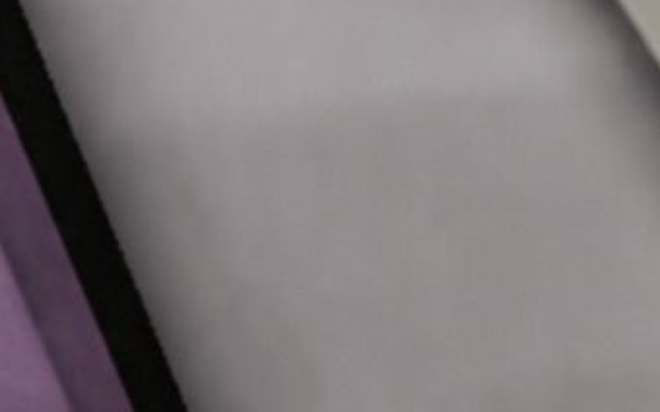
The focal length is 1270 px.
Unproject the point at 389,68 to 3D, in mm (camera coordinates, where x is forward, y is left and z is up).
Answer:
(145, -7, 16)

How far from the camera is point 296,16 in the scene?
5.74 inches

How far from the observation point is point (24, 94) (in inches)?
5.61

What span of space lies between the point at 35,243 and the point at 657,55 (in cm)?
6.7

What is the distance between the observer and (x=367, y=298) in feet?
0.49

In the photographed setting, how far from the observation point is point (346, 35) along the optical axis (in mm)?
145

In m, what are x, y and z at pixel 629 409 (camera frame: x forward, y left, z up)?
(0.148, -0.036, -0.024)

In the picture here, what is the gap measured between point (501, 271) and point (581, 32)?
29 mm

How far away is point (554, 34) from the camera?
14.1 centimetres

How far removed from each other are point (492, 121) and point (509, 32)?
0.01 meters

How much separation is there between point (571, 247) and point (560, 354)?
1.3cm

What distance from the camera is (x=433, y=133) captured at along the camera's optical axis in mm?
146

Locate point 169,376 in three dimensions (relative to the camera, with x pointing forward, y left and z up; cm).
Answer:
(15.4, 1.9, -2.0)

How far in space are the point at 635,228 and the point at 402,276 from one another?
0.03 metres

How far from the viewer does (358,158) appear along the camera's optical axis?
0.15m

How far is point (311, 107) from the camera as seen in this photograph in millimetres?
148

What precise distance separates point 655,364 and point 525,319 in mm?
16

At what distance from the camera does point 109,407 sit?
5.38 inches
